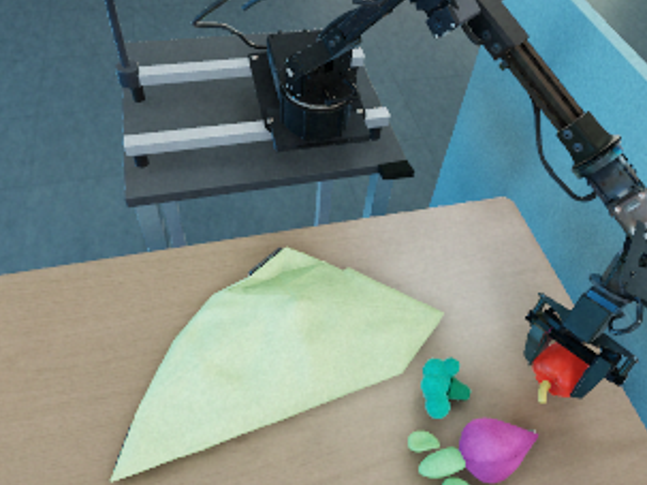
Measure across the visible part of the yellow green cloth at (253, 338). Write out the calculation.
Real size ≈ 15.1 cm
Edge pixels: (233, 284), (285, 418)
Apparent size = √((285 − 233)² + (418 − 284)²) = 144 px
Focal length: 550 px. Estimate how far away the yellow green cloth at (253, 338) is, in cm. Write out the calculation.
Depth = focal length × real size ÷ apparent size = 550 × 15.1 ÷ 144 = 57.7 cm
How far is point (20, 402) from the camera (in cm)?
51.6
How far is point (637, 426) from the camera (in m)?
0.558
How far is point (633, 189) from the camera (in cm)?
46.9
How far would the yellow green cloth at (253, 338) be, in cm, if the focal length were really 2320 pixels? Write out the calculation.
Depth = focal length × real size ÷ apparent size = 2320 × 15.1 ÷ 144 = 243.3 cm
